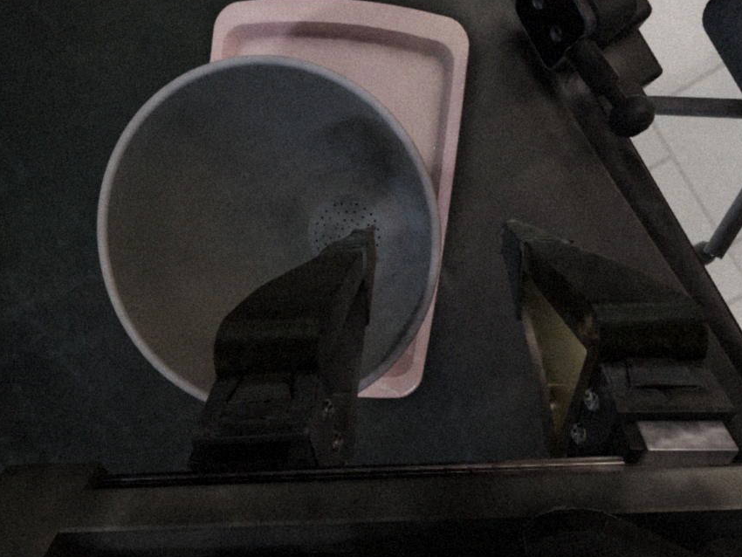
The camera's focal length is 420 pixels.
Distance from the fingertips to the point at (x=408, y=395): 5.5 inches.
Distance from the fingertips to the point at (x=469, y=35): 5.7 inches.
